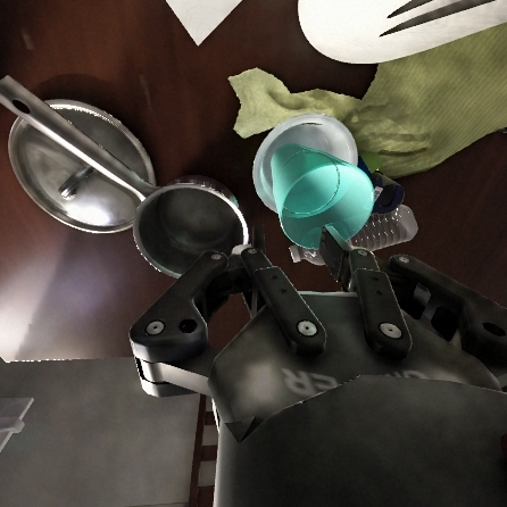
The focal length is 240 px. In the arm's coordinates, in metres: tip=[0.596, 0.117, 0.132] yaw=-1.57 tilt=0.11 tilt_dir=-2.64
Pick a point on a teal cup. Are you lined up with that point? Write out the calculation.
Teal cup: pixel (340, 185)
Spot straight below the gripper: (262, 163)
Offset right in the image ≈ 0.080 m
Offset up in the image ≈ 0.000 m
Image right, in the arm's axes = (cos(yaw), sin(yaw)) = (cos(-1.57), sin(-1.57)) = (0.001, -1.000)
Image up, in the arm's axes = (-sin(yaw), cos(yaw)) = (1.000, 0.001)
Move = offset right · image right + offset up · image up = 0.080 · (0.001, -1.000) + 0.000 · (1.000, 0.001) = (0.000, -0.080) m
Goal = tip + move = (0.596, 0.117) + (0.000, -0.080) = (0.596, 0.037) m
Distance to move = √(0.000² + (-0.080)²) = 0.080 m
Lined up (within 0.02 m)? 0.080 ≥ 0.02, so no
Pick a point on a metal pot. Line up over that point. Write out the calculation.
Metal pot: pixel (161, 237)
Spot straight below the gripper: (262, 163)
Offset right in the image ≈ -0.157 m
Offset up in the image ≈ -0.113 m
Image right, in the arm's axes = (cos(yaw), sin(yaw)) = (cos(-1.57), sin(-1.57)) = (0.001, -1.000)
Image up, in the arm's axes = (-sin(yaw), cos(yaw)) = (1.000, 0.001)
Move = offset right · image right + offset up · image up = -0.157 · (0.001, -1.000) + (-0.113) · (1.000, 0.001) = (-0.113, 0.157) m
Goal = tip + move = (0.596, 0.117) + (-0.113, 0.157) = (0.483, 0.274) m
Distance to move = √((-0.113)² + 0.157²) = 0.193 m
Already lined up (within 0.02 m)? 0.193 ≥ 0.02, so no
